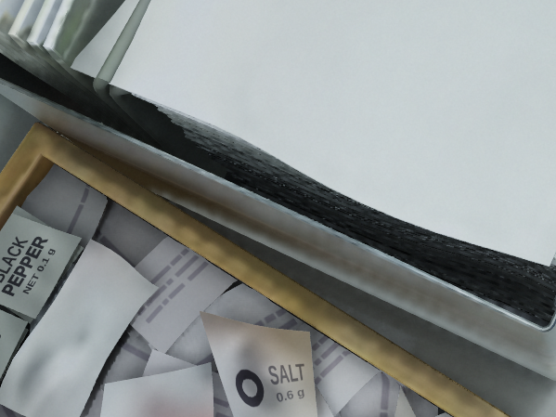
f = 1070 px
The real-world distance between the pepper packet at <39, 267> and the napkin at <390, 56> is approximately 5 in.
In the depth comparison of the pepper packet at <39, 267> and the napkin at <390, 56>, the closer one is the napkin.
Measured point to point, the white packet at <91, 323> and point <95, 42> are 3 in apart.
